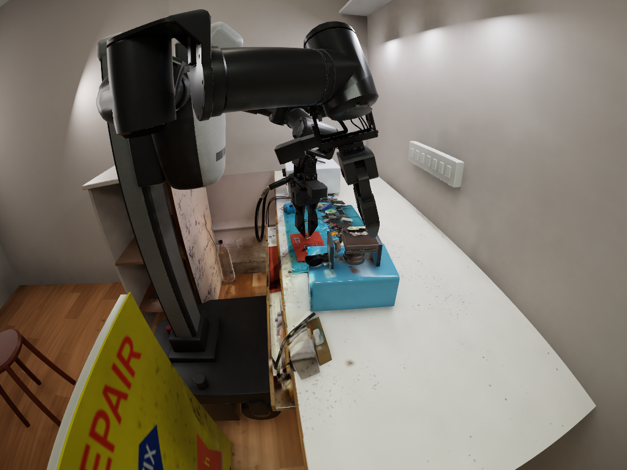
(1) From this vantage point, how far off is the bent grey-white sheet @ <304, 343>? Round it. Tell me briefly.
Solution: Estimated at 23 in.
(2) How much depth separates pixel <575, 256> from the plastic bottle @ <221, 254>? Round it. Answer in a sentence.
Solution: It's 56 in farther away.
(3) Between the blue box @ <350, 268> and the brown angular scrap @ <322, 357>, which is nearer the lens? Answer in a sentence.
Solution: It looks like the brown angular scrap is nearer.
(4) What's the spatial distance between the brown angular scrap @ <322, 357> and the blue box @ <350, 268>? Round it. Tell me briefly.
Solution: Estimated: 9 in.
